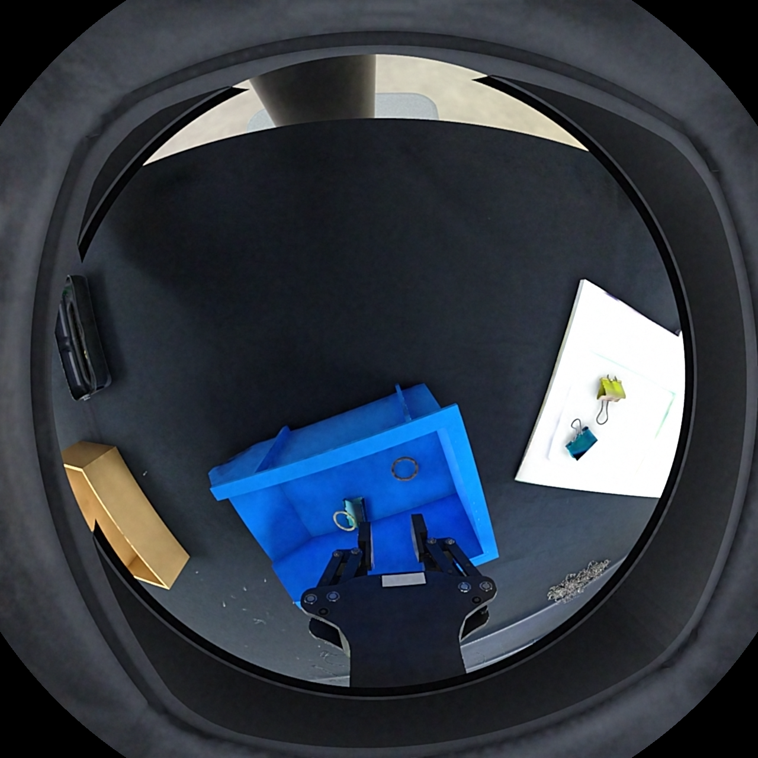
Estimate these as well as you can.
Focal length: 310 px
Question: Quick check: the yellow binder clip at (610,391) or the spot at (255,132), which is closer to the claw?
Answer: the yellow binder clip at (610,391)

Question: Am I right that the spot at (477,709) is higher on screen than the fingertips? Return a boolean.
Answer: false

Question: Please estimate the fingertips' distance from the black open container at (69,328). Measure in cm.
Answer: 33.5 cm

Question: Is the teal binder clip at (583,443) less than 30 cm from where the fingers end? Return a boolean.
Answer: true

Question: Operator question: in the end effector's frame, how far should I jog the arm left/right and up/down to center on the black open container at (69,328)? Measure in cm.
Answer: left: 30.1 cm, up: 13.9 cm

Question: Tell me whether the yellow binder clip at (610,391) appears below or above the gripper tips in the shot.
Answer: above

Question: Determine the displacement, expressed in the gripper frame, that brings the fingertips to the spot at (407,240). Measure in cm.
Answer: right: 1.3 cm, up: 18.4 cm, forward: 5.0 cm

